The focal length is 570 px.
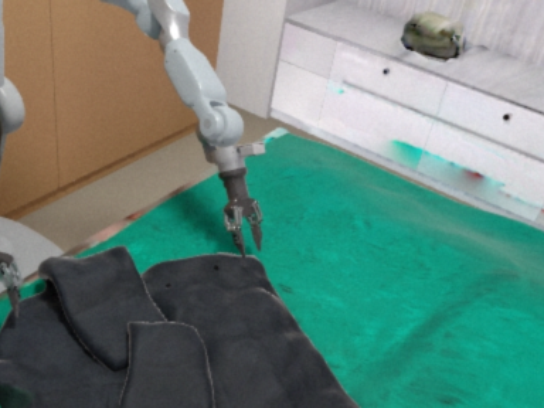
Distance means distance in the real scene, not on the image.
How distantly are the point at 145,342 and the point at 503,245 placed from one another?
109.8cm

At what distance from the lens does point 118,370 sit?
103.7 cm

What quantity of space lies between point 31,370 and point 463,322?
0.902 metres

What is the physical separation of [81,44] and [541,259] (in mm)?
1688

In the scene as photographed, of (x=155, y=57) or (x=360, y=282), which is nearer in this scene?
(x=360, y=282)

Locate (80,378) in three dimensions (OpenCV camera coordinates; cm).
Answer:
(-33.9, 30.9, 101.7)

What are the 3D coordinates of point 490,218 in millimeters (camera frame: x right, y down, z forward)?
(687, 47, 1782)

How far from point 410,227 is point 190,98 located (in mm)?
709

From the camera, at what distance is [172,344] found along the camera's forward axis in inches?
40.81

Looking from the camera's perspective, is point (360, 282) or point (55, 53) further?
point (55, 53)

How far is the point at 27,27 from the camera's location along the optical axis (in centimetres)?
184.6

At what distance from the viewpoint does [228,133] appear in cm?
127.0

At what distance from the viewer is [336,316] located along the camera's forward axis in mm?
1282

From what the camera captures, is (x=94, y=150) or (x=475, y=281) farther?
(x=94, y=150)

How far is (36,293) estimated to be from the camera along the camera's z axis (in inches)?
47.59

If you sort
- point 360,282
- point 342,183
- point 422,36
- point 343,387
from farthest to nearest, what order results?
point 422,36 > point 342,183 > point 360,282 > point 343,387

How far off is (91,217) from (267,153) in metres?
0.853

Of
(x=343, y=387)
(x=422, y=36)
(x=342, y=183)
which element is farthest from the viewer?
(x=422, y=36)

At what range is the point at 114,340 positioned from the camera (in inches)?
41.71

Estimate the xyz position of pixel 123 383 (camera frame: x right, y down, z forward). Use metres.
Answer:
(-0.263, 0.319, 1.023)

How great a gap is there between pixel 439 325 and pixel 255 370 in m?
0.464

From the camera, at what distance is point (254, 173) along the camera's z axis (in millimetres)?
1717

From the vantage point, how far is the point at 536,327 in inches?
52.21
